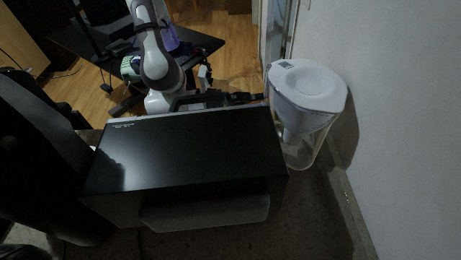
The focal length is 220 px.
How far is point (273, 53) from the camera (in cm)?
200.4
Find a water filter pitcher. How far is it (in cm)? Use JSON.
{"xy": [292, 75], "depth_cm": 50.2}
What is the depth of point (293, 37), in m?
0.910
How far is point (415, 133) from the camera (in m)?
0.301
